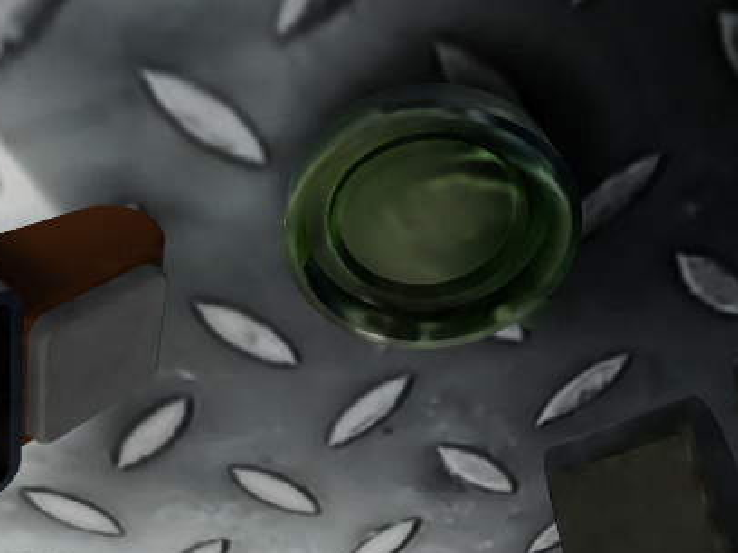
Operator: Estimate how far point <321, 268> lies from the green glass cup near <364, 237> in the physical scene. No need to be exact. Use a full sentence.
Robot: The straight-line distance between the green glass cup near <364, 237> and point <321, 268> is 0.01 m.
Operator: What's the camera's distance to the green glass cup near <364, 237>? No need to be exact. Use a full sentence.
Robot: The depth of the green glass cup near <364, 237> is 0.17 m.
Operator: Let me know how far beyond point <208, 24> point <321, 268> sits along the viewing direction. No need to be exact. Use a full sentence.
Robot: With point <208, 24> set to zero depth, point <321, 268> sits at 0.03 m.
Operator: Guess how far point <286, 132> is from the lens. No need to be exact. Use a full sentence.
Robot: Measured from the camera, point <286, 132> is 0.16 m away.
Operator: What distance separates point <93, 347> from the camera? No need to be exact. Use a full sentence.
Robot: In this image, the depth of point <93, 347> is roughly 0.13 m.
Operator: camera to point <58, 291> distance pls
No need to be exact. Use a full sentence.
Robot: Relative to the camera, point <58, 291> sits at a depth of 0.13 m.
Operator: point <485, 537> or point <556, 121> nearer to camera
Use a full sentence.
Robot: Comparing point <485, 537> and point <556, 121>, the smaller distance from the camera belongs to point <556, 121>.
